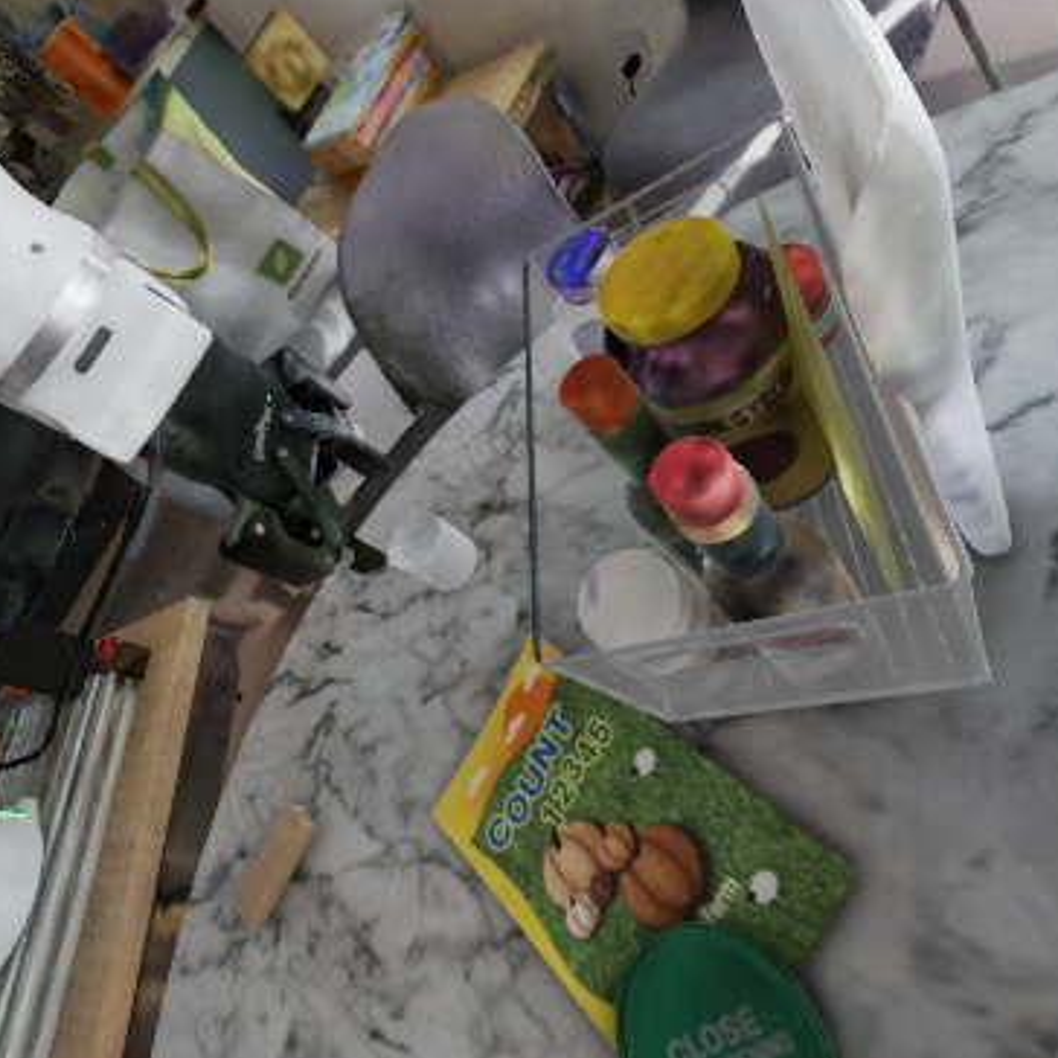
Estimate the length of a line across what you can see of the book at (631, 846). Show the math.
Actual size ≈ 13.0 cm
Opposite edges: (547, 961), (700, 754)
Apparent size = √((700 − 547)² + (961 − 754)²) = 257 px
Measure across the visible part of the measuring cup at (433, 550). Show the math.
Actual size ≈ 6.5 cm
Opposite edges: (394, 532), (473, 569)
Apparent size = √((473 − 394)² + (569 − 532)²) = 87 px
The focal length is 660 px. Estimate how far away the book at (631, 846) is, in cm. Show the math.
Distance from the camera = focal length × actual size ÷ apparent size = 660 × 13.0 ÷ 257 = 33.4 cm
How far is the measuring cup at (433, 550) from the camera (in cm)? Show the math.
Distance from the camera = focal length × actual size ÷ apparent size = 660 × 6.5 ÷ 87 = 49.3 cm
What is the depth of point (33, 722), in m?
0.831
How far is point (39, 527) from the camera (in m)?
0.317
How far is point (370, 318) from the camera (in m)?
0.763
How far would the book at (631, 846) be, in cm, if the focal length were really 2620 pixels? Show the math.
Distance from the camera = focal length × actual size ÷ apparent size = 2620 × 13.0 ÷ 257 = 132.5 cm
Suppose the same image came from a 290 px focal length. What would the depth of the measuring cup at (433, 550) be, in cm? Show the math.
Distance from the camera = focal length × actual size ÷ apparent size = 290 × 6.5 ÷ 87 = 21.7 cm
